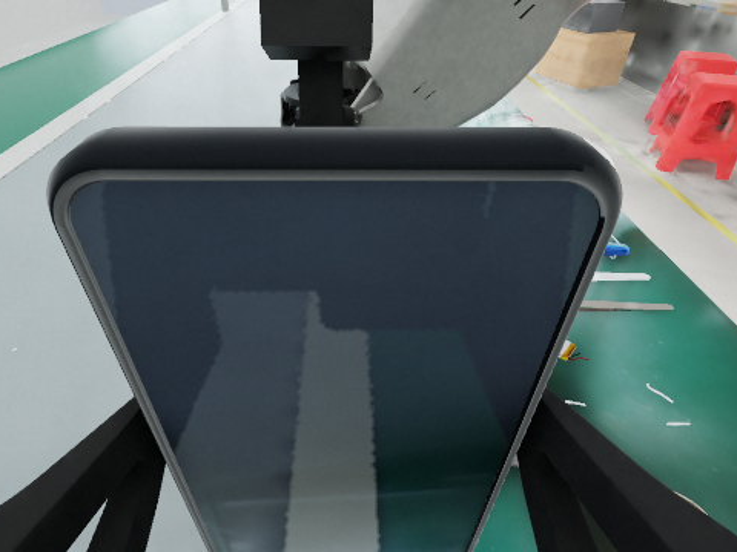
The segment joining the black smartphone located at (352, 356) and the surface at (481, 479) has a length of 53mm.
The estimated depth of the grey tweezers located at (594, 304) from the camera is 382mm.
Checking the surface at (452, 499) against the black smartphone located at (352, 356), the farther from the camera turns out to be the surface at (452, 499).
